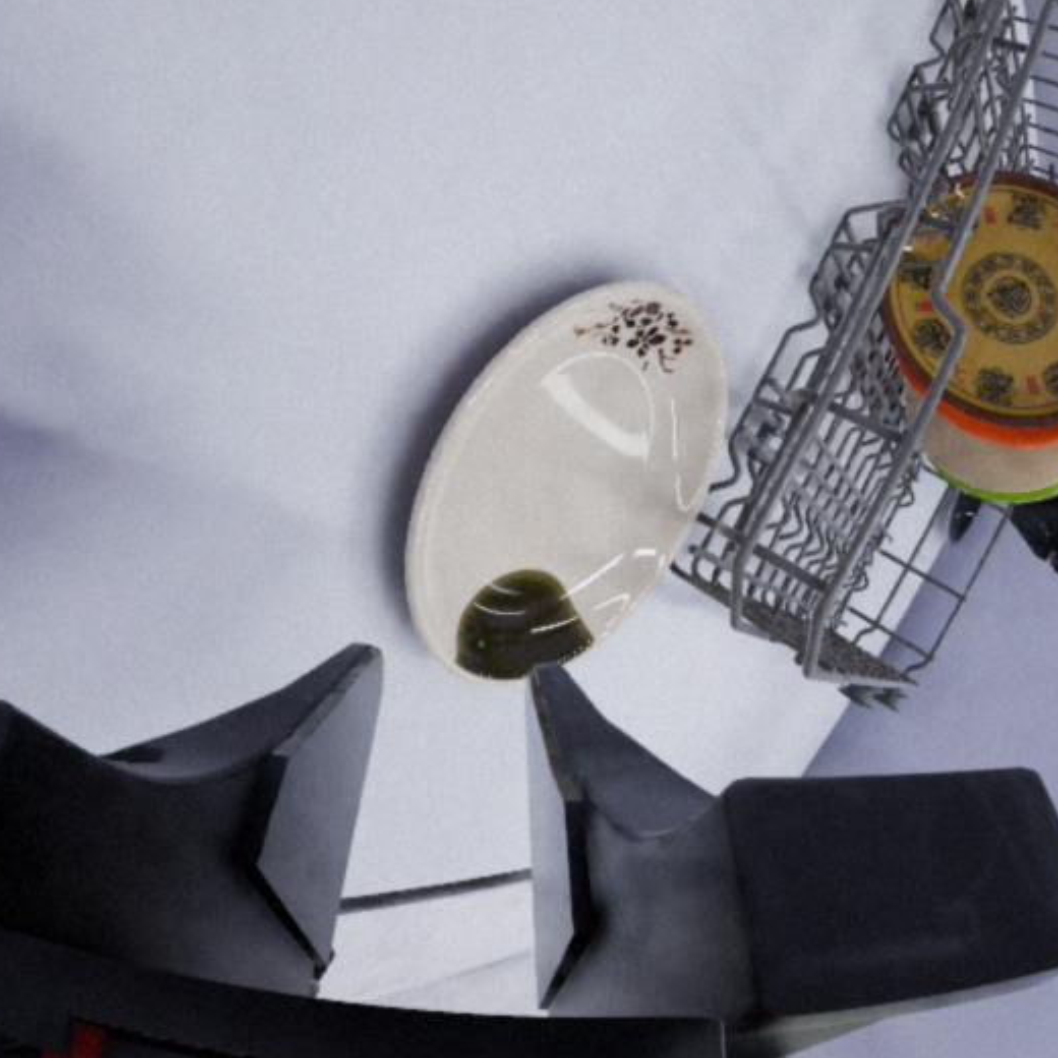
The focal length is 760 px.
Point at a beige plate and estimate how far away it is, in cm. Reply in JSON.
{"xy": [495, 550], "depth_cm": 26.2}
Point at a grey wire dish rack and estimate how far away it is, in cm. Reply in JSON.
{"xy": [810, 645], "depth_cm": 24.8}
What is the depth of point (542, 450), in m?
0.253
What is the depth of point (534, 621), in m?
0.294
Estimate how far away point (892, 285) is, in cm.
36.2
